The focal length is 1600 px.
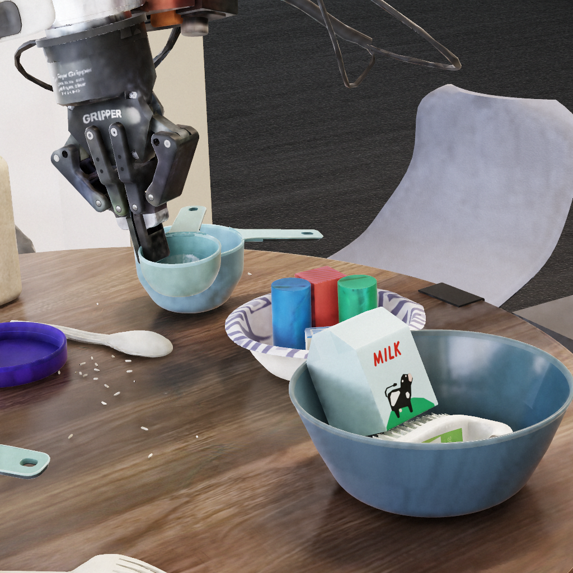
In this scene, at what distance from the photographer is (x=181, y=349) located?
123.6 centimetres

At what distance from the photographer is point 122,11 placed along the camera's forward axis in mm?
1111

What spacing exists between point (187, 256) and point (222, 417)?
0.473 feet

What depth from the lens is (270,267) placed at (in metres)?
1.41

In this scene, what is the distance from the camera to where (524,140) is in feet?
9.54

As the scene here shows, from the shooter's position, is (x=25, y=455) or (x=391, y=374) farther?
(x=391, y=374)

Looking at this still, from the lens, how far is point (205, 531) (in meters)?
0.96

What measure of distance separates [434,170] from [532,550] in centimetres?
215.7

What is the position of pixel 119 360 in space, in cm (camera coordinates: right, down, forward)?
(-12.7, 5.6, 122.1)

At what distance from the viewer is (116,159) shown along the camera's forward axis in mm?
1151

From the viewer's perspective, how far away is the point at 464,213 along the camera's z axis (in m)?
2.98

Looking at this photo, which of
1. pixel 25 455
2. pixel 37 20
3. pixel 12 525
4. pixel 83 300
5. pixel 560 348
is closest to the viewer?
pixel 25 455

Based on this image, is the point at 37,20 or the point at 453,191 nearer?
the point at 37,20

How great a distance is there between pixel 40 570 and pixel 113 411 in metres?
0.22

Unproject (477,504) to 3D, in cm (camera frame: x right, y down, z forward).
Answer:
(11.3, 12.9, 95.1)

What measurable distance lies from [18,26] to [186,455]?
31.7cm

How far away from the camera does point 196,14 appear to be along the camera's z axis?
1167 mm
